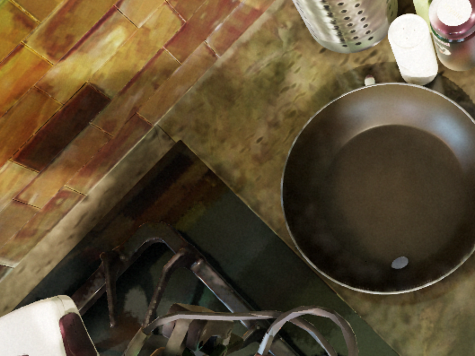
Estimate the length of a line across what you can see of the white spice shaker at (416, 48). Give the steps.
True size ≈ 3.7 cm
Edge pixels: (394, 54), (432, 45)
Size in the image = √((432 - 394)² + (54 - 45)²) = 39 px
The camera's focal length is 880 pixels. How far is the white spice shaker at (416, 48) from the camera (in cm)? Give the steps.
Depth = focal length · true size / size in the image = 880 · 3.7 / 39 = 83.5 cm
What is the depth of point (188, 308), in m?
0.577
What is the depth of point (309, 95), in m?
0.895
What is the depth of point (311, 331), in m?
0.466
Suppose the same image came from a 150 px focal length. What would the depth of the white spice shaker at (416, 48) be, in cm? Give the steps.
Depth = focal length · true size / size in the image = 150 · 3.7 / 39 = 14.2 cm
